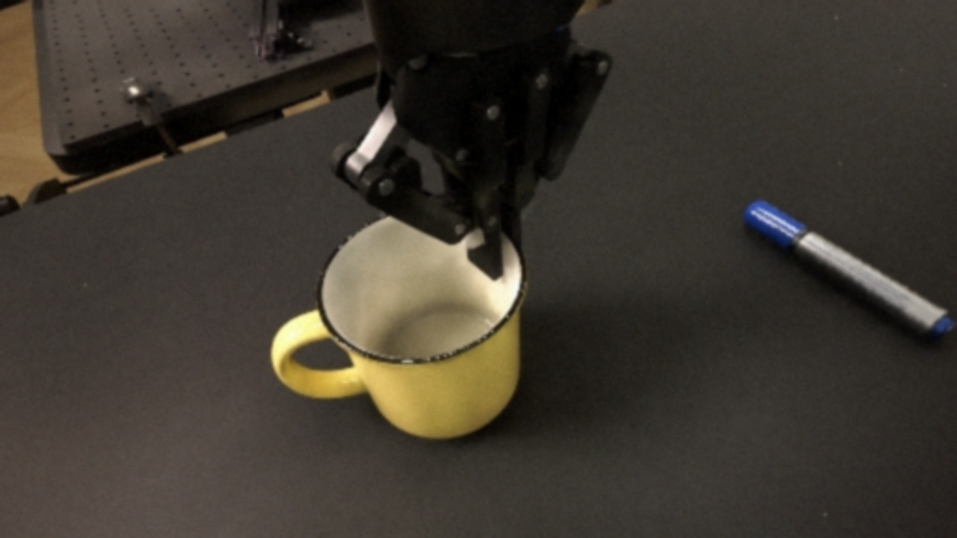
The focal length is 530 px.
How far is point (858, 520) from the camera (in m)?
0.239
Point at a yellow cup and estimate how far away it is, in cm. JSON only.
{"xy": [440, 324], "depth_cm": 31.9}
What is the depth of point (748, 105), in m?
0.467
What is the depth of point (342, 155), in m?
0.190
